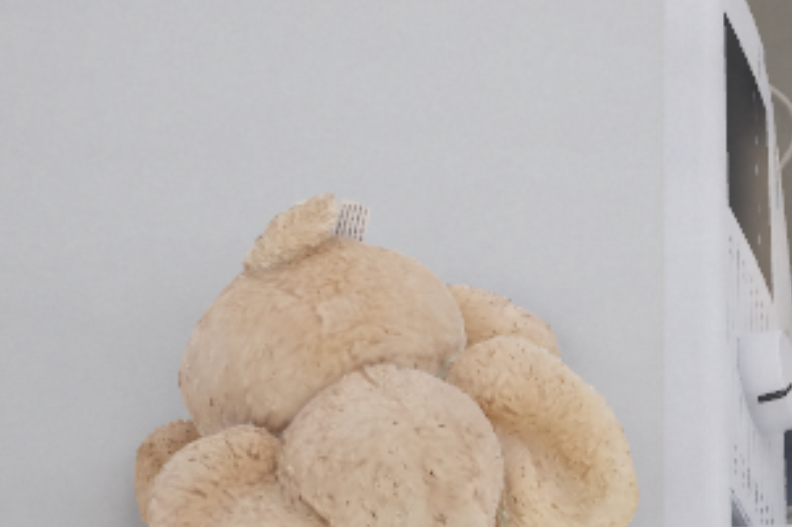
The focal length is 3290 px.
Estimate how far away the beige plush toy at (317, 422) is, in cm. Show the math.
Physical size ≈ 21.8 cm
Opposite edges: (136, 488), (555, 338)
Size in the image = √((555 − 136)² + (488 − 338)²) = 445 px
Depth = focal length × physical size / size in the image = 3290 × 21.8 / 445 = 161.2 cm
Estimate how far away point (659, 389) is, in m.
1.66
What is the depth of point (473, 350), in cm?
156.5
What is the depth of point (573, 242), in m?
1.73
